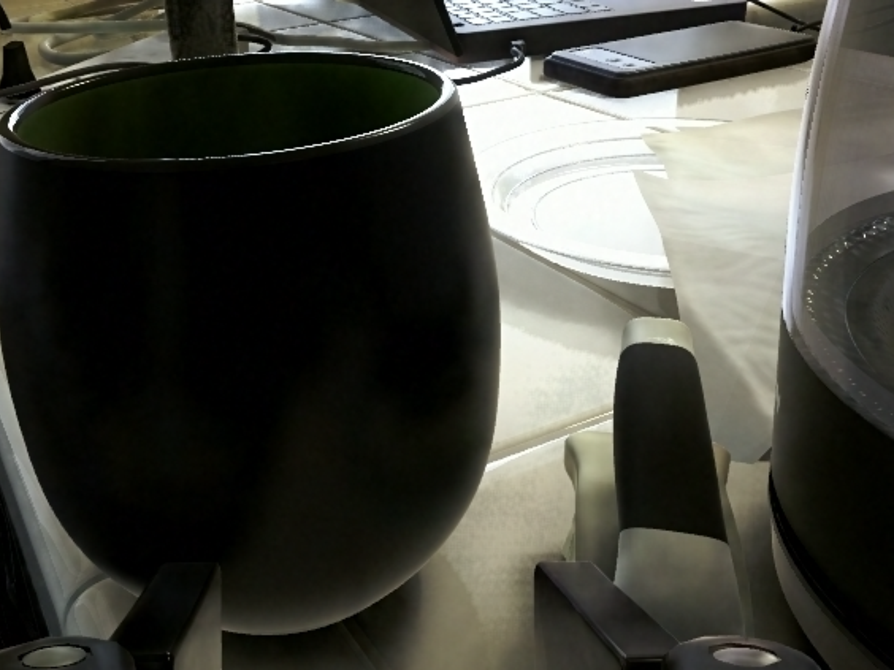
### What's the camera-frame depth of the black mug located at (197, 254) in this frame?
It's roughly 15.5 cm from the lens.

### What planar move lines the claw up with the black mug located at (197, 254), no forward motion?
Move 2.7 cm left and 4.9 cm up.

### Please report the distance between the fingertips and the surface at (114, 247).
That's about 7.5 cm.

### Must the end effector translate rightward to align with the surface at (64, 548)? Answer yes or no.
No.

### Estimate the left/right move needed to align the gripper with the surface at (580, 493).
Around 4.7 cm right.

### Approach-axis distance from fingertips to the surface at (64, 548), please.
About 11.6 cm along the axis.

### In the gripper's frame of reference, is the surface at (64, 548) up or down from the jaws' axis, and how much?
Shift 1.6 cm down.

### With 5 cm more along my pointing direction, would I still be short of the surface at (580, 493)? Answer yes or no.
Yes.

